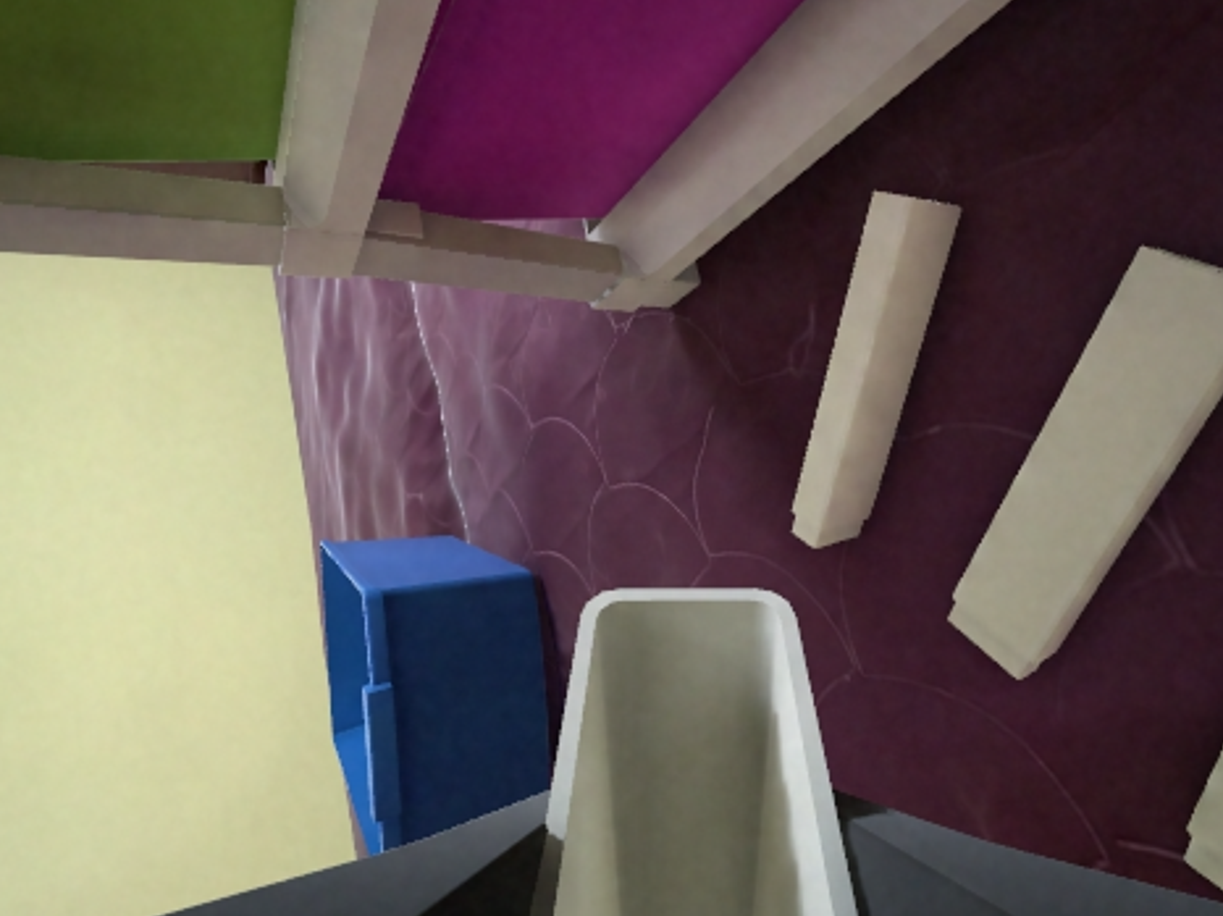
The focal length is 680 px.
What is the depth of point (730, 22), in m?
0.277
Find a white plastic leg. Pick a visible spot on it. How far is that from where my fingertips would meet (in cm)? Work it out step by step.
Where the fingertips would meet: at (691, 848), depth ≈ 7.0 cm
White plastic leg: at (917, 266), depth ≈ 28.0 cm
Forward = object depth - fingertip depth = 28.0 - 7.0 = 21.0 cm
Right of the fingertips ≈ 9.8 cm
Down from the fingertips ≈ -9.4 cm
Distance = sqrt(forward^2 + right^2 + down^2) = sqrt(21.0^2 + 9.8^2 + (-9.4)^2) = 25.0 cm
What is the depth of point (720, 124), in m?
0.316
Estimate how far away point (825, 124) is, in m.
0.283
